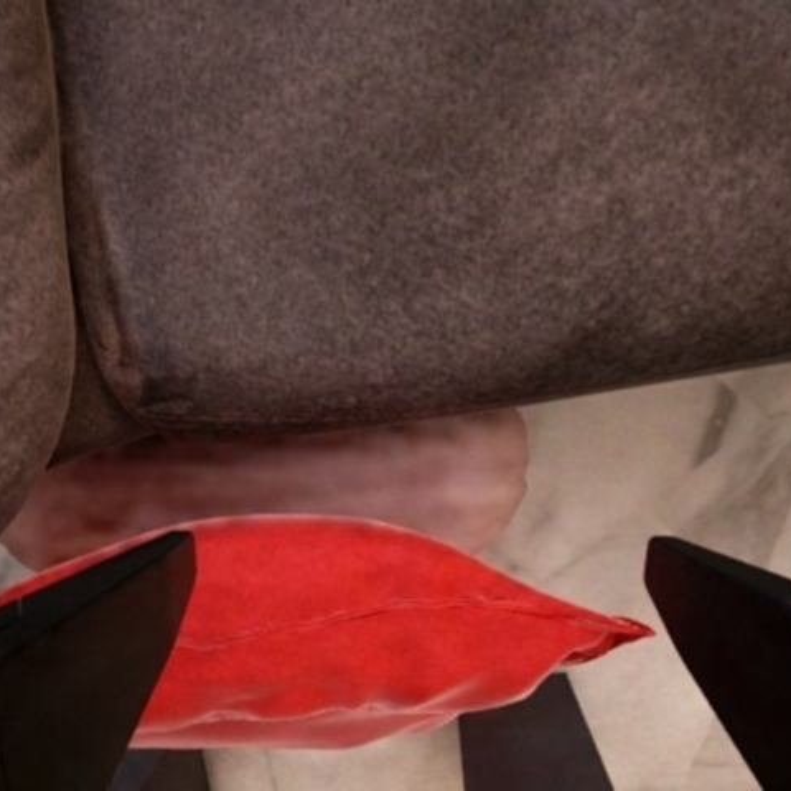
Find the depth of pixel <285, 473>. In centimeters, please. 39.1
how much to nudge the hand left or right for pixel <285, 473>
In centimeters, please. 7.1 left
If the gripper moves 37cm in the direction it points, is it still short of pixel <724, 333>, or not? no
